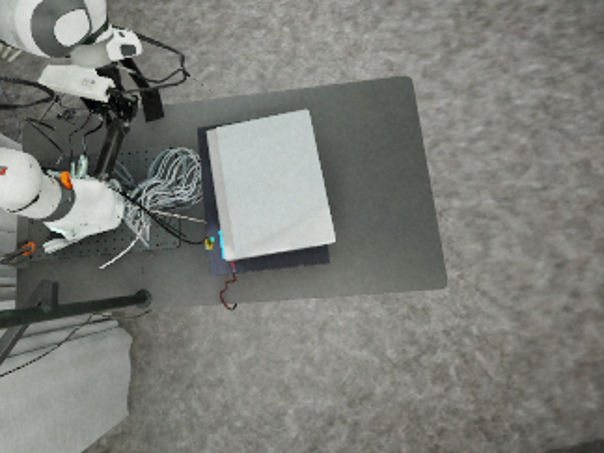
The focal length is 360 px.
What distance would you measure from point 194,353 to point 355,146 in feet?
4.591

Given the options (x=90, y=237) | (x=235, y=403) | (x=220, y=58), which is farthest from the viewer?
(x=220, y=58)

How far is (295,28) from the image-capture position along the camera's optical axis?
218.0cm

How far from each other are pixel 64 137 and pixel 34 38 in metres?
0.639

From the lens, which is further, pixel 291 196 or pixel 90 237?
pixel 90 237

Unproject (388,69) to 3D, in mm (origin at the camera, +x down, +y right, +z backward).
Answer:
(-918, 472, -2179)

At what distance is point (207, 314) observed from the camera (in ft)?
6.186

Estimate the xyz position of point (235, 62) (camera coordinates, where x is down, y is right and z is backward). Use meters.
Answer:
(-1.003, -0.425, -2.119)

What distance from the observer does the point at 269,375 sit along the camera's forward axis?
186.8 centimetres

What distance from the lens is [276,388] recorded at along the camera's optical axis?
186.2 cm

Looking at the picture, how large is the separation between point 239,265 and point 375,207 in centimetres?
40.6

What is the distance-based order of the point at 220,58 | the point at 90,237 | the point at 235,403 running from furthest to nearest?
the point at 220,58, the point at 235,403, the point at 90,237

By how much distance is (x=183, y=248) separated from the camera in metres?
0.978

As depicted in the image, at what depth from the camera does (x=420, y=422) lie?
6.234 ft

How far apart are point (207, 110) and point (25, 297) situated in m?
0.764

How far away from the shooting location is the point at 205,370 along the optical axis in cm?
184.3

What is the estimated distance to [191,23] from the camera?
7.014 ft

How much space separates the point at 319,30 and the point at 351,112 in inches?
55.87

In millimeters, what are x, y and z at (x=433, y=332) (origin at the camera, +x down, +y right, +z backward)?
(529, 624, -1970)

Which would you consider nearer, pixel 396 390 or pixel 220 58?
pixel 396 390

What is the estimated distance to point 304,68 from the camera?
2.144 m

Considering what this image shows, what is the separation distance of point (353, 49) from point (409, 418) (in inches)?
79.41

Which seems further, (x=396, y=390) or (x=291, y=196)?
(x=396, y=390)
